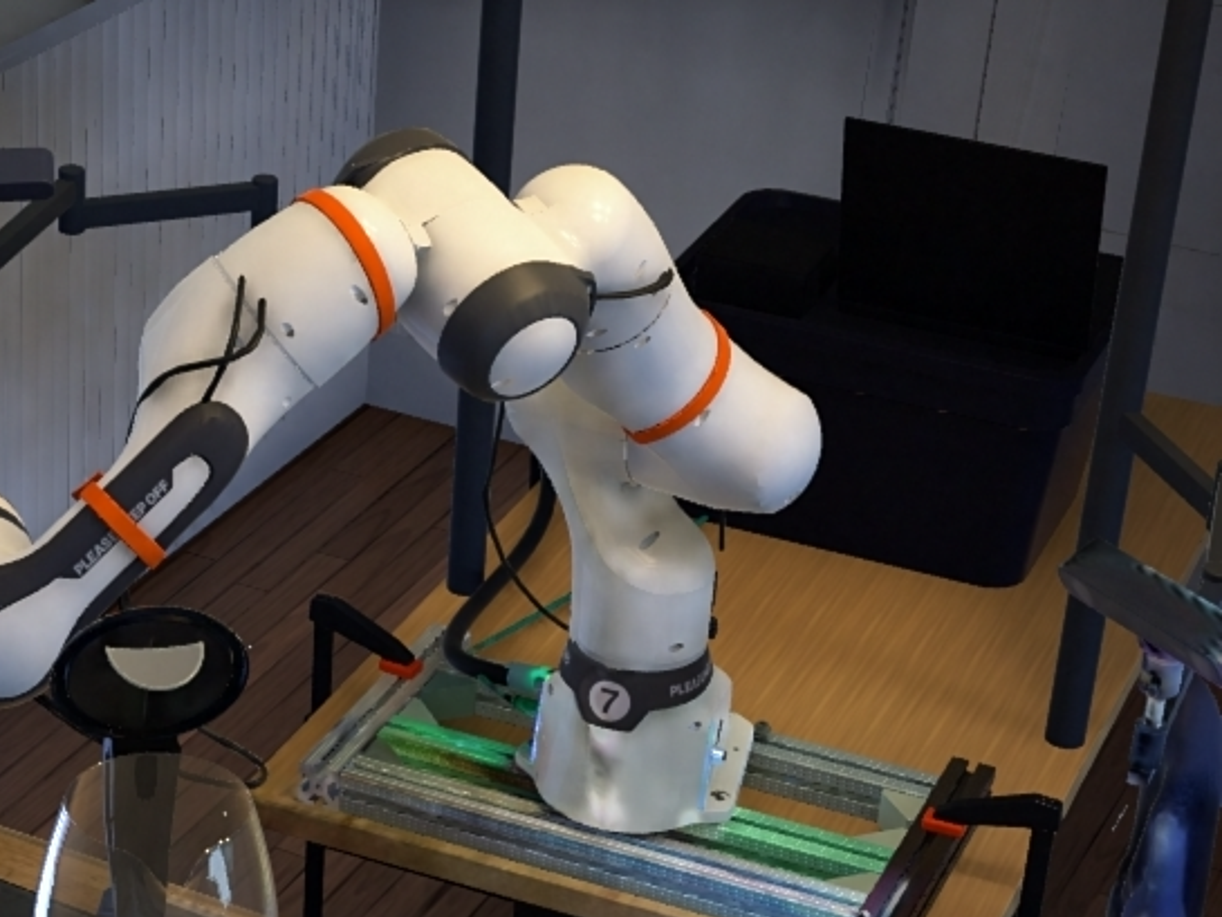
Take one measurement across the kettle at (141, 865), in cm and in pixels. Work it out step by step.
Real size ~ 13.2 cm
Endpoints: (42, 865), (270, 865)
Apparent size = 270 - 42 = 228 px
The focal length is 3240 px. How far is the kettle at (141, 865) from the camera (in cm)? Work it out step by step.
Depth = focal length * real size / apparent size = 3240 * 13.2 / 228 = 187.6 cm
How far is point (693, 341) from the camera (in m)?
2.347
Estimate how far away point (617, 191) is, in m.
2.229
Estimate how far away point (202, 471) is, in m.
2.085
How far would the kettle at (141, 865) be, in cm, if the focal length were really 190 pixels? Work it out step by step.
Depth = focal length * real size / apparent size = 190 * 13.2 / 228 = 11.0 cm
